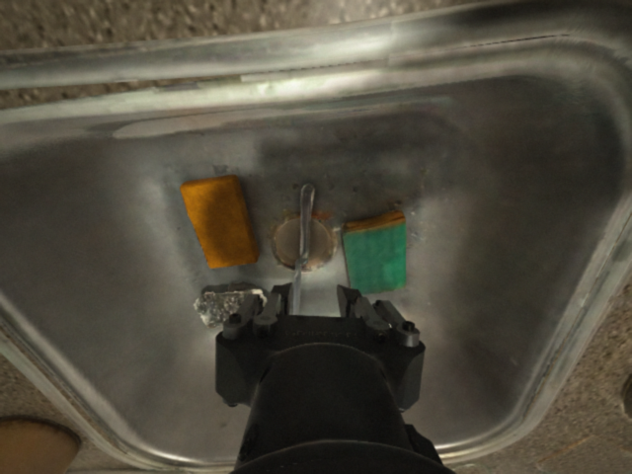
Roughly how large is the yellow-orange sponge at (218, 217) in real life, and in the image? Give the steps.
Actual size ~ 11.1 cm
Edges: (207, 177), (232, 266)
Size in pixels = sqrt((232 - 207)**2 + (266 - 177)**2) = 92 px
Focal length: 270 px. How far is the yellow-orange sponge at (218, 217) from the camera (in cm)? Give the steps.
Distance = focal length * actual size / size in pixels = 270 * 11.1 / 92 = 32.6 cm
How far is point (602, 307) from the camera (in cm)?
18.1
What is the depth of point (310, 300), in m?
0.39
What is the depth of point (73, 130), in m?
0.19
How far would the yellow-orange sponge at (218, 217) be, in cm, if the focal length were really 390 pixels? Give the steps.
Distance = focal length * actual size / size in pixels = 390 * 11.1 / 92 = 47.1 cm
